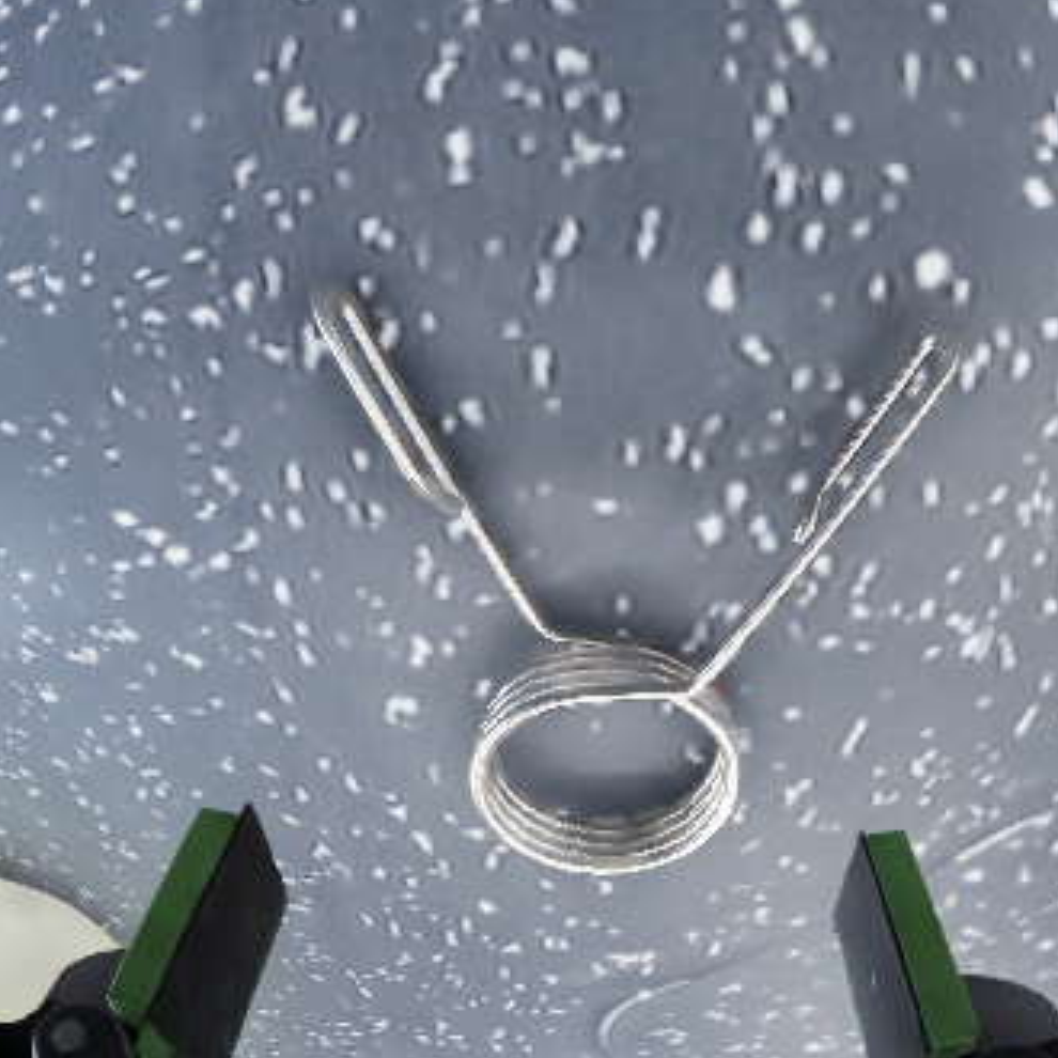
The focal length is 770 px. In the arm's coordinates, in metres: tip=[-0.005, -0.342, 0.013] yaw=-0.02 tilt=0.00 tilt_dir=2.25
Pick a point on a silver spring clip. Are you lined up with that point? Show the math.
Silver spring clip: pixel (578, 681)
Spot straight below the gripper: (565, 697)
Error right in the image ≈ 0.002 m
Error up in the image ≈ 0.000 m
Image right, in the arm's axes = (cos(yaw), sin(yaw)) = (cos(-0.02), sin(-0.02)) = (1.000, -0.020)
Image up, in the arm's axes = (-sin(yaw), cos(yaw)) = (0.020, 1.000)
Move = error right × image right + error up × image up = 0.002 × (1.000, -0.020) + 0.000 × (0.020, 1.000) = (0.002, 0.000) m
Target = tip + move = (-0.005, -0.342) + (0.002, 0.000) = (-0.003, -0.342) m
Distance to move = √(0.002² + 0.000²) = 0.002 m
Lined up (within 0.02 m)? 0.002 < 0.02, so yes
